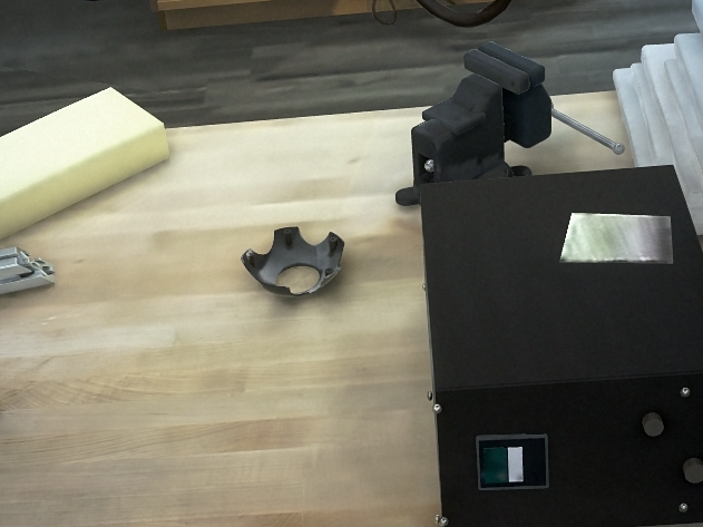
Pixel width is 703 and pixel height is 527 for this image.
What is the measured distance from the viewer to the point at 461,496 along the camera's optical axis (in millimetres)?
1226

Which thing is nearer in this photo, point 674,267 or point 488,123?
point 674,267

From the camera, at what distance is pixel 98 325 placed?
154.7cm

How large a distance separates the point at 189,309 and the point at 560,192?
17.07 inches

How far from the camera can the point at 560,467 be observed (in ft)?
3.973

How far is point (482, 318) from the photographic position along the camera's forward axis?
125.6 cm

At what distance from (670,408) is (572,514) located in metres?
0.130

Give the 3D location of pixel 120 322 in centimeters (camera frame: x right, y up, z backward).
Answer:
(-25.3, -6.5, -154.7)

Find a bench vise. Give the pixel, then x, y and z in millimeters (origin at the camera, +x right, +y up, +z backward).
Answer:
[458, 144], at (122, 136, -1601)

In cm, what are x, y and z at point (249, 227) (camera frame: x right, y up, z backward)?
(-12.1, 4.2, -166.5)

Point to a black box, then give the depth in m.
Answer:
(535, 378), 1.186 m

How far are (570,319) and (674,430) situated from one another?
132 millimetres

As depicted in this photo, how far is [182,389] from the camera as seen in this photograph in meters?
1.448

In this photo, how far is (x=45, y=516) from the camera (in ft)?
4.349

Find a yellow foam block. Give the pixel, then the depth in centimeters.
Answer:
[60, 152], 174.6 centimeters

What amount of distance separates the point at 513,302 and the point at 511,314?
0.057 ft

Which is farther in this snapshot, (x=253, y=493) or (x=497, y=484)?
(x=253, y=493)

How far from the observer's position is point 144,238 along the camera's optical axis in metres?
1.669

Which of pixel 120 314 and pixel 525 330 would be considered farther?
pixel 120 314

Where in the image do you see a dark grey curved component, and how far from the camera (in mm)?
(322,255), 1589 mm

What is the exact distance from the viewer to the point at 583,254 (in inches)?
51.70
